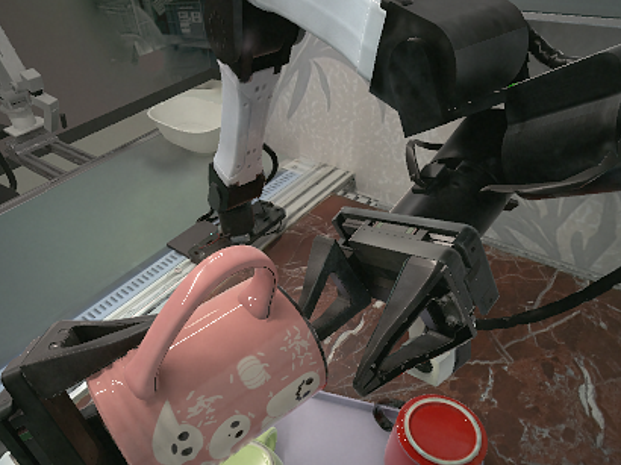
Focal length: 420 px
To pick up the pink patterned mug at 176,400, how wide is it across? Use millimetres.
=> 117 millimetres
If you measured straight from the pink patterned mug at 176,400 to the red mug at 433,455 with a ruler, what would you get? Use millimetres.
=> 286 millimetres
